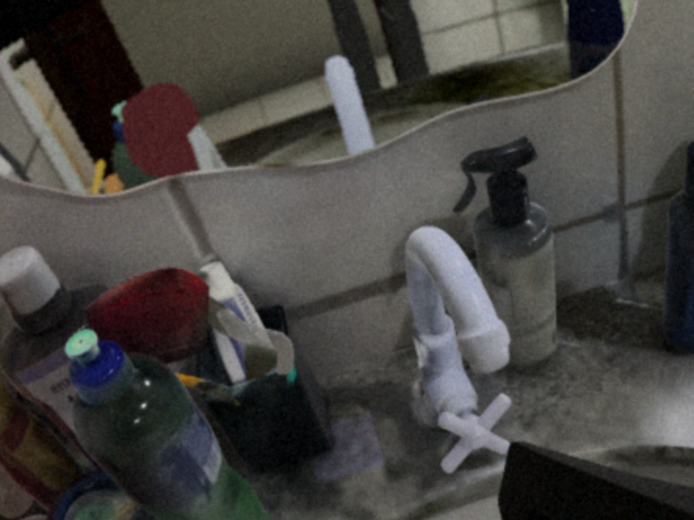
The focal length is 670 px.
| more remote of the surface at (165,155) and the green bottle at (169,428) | the surface at (165,155) |
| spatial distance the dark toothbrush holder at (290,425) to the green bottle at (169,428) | 5.9 inches |
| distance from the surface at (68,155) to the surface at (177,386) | 6.2 inches |
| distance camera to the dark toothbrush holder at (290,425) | 17.0 inches |
